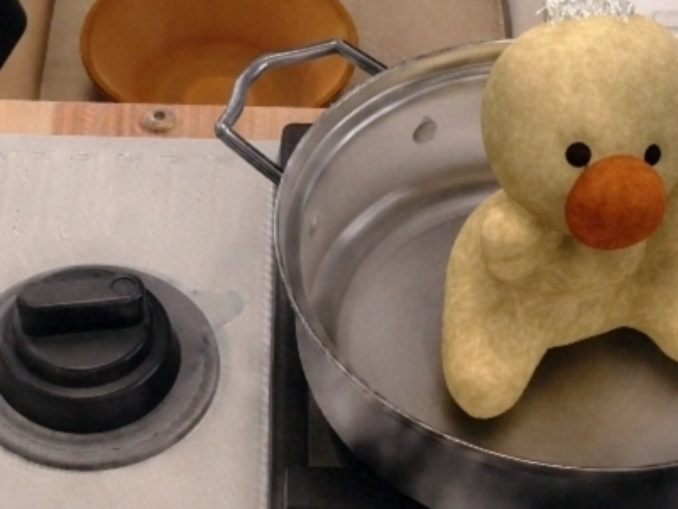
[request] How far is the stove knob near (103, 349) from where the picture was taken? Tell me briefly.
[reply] About 0.338 m from the camera.
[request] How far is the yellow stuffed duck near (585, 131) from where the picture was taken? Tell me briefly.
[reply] 0.288 m from the camera.
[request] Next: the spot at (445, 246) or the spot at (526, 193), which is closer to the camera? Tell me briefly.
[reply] Looks like the spot at (526, 193).
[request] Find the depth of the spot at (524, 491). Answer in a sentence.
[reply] That's 0.291 m.
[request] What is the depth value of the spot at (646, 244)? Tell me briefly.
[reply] Depth: 0.317 m.
